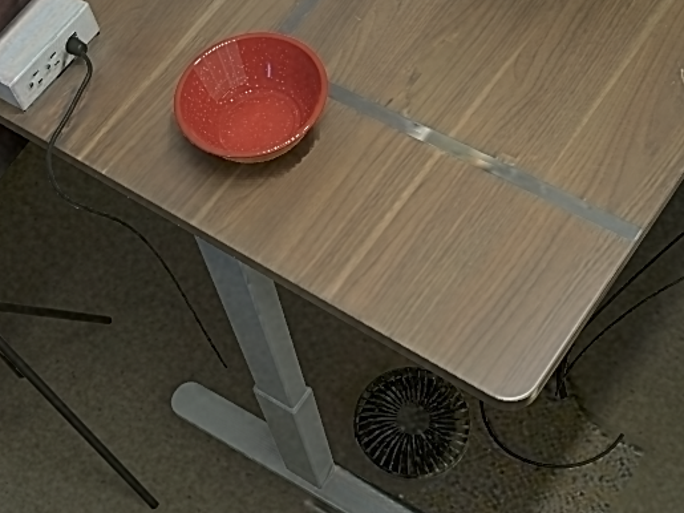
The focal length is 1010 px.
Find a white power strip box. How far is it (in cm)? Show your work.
Position in the image: (24, 47)
Opposite edges: (10, 22), (63, 71)
Size in the image = √((63 − 10)² + (71 − 22)²) = 72 px
Physical size ≈ 8.2 cm
Distance = focal length × physical size / size in the image = 1010 × 8.2 / 72 = 115.0 cm
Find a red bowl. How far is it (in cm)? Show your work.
Position in the image: (247, 109)
Opposite edges: (199, 148), (303, 43)
Size in the image = √((303 − 199)² + (148 − 43)²) = 148 px
Physical size ≈ 16.5 cm
Distance = focal length × physical size / size in the image = 1010 × 16.5 / 148 = 112.6 cm
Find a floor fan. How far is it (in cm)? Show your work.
Position in the image: (400, 428)
Opposite edges: (360, 395), (463, 454)
Size in the image = √((463 − 360)² + (454 − 395)²) = 119 px
Physical size ≈ 20.7 cm
Distance = focal length × physical size / size in the image = 1010 × 20.7 / 119 = 175.7 cm
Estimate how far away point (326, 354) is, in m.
1.955
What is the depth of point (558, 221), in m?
1.002
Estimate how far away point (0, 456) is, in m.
1.988
